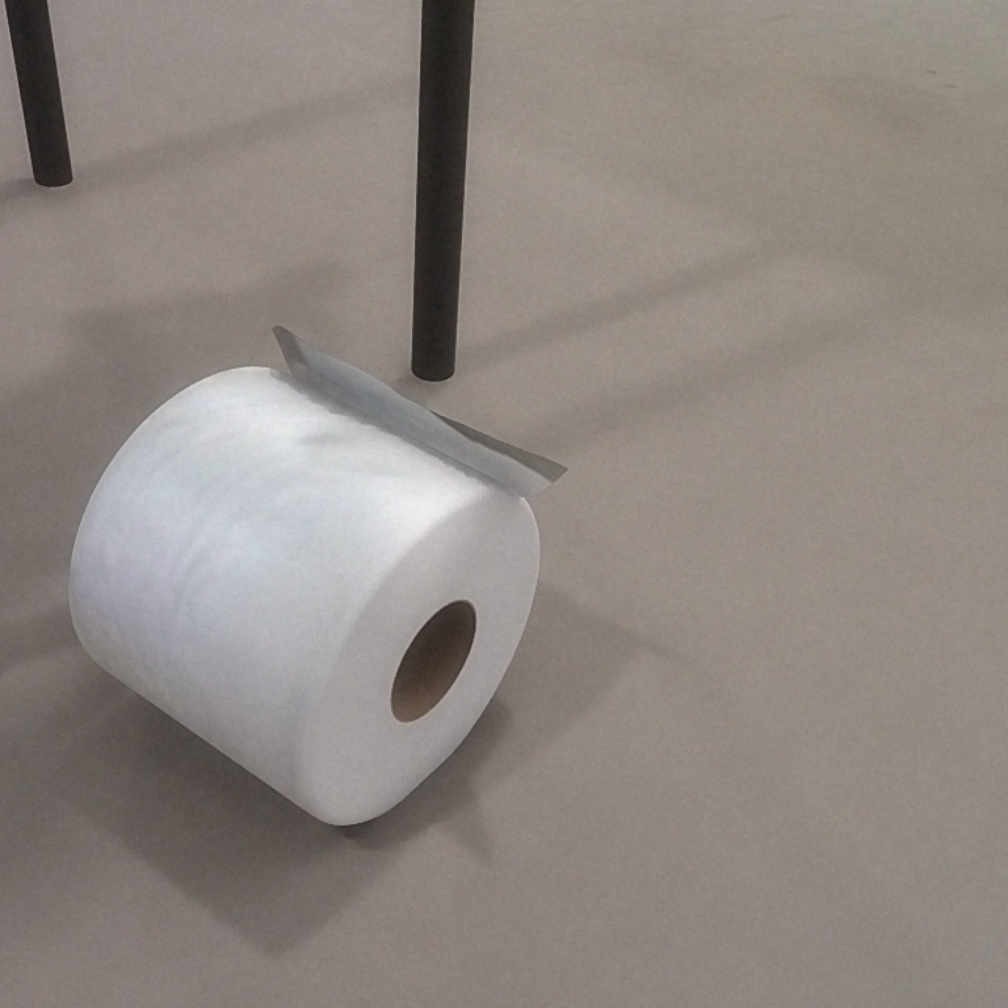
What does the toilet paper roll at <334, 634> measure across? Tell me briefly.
14.7 centimetres
